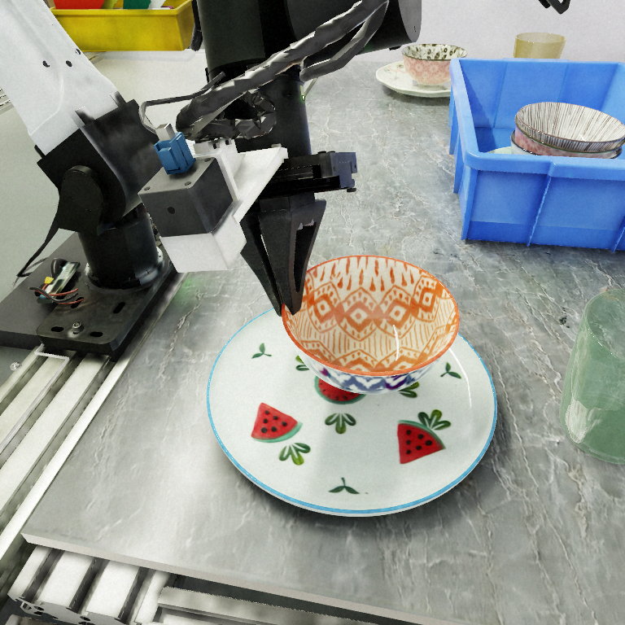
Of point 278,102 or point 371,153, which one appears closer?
point 278,102

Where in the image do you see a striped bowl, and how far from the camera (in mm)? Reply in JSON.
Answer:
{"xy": [536, 118], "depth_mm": 601}

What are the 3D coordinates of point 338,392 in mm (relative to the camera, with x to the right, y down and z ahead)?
(19, 60, 378)

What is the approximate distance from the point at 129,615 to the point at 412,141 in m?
0.69

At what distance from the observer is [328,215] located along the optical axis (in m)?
0.60

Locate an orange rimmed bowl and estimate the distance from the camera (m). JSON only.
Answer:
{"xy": [379, 321], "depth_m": 0.388}

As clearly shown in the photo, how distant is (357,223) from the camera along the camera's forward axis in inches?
22.85

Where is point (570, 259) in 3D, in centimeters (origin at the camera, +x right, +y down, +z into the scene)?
(26.4, -5.4, 51.8)

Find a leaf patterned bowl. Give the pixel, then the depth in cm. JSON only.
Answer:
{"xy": [430, 62], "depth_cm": 86.8}

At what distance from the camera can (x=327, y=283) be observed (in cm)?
38.0

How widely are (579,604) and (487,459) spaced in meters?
0.09

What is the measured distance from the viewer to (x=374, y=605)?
0.27m

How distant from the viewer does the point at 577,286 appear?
0.48 m

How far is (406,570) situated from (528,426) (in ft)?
0.46

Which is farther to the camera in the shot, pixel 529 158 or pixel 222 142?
pixel 529 158

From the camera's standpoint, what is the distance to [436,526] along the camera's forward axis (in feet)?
1.00

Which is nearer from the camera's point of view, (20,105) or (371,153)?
(20,105)

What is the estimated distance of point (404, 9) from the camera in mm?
256

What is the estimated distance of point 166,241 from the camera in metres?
0.25

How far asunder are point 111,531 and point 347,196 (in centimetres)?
45.8
